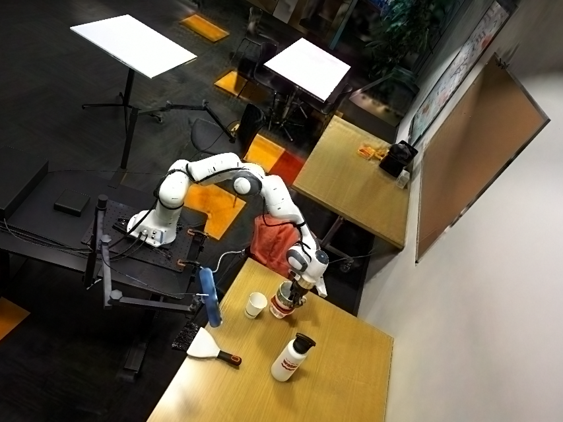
> What's the z-distance of the surface at (407, 200) from the camera? Report lengths in m. Digits only.
3.49
> Can you measure the surface at (369, 374) to the surface at (407, 200)? Report lengths in m. Digits only.
1.83
> If you measured from the camera, would the white water bottle near (292, 360) or the surface at (356, 299) be closer?
white water bottle near (292, 360)
> how far away is the white cup near (251, 310) from the camera in this shot
Report lengths in m. Digits only.
1.94
> If I'm looking through this camera, how far away is the surface at (345, 160)? Report lengths in m. Digits only.
3.55
> Is distance camera to the surface at (300, 313) smaller than 1 m?
No.
> Along the viewing direction, how far away is the surface at (57, 170)? Report lengths in m. Digits only.
2.11
